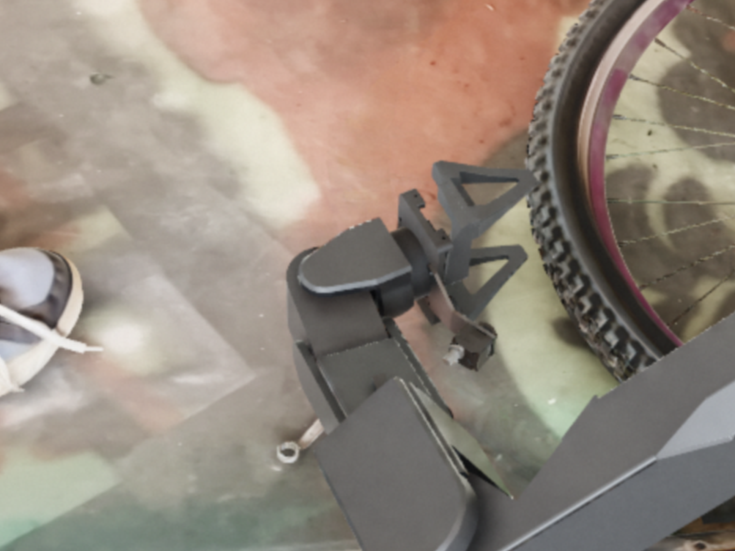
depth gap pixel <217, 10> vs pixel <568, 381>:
30 centimeters
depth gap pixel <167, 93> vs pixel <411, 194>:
28 centimeters
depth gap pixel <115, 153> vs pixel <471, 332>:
25 centimeters
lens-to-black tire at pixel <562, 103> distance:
177 centimeters
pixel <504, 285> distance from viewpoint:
173 centimeters
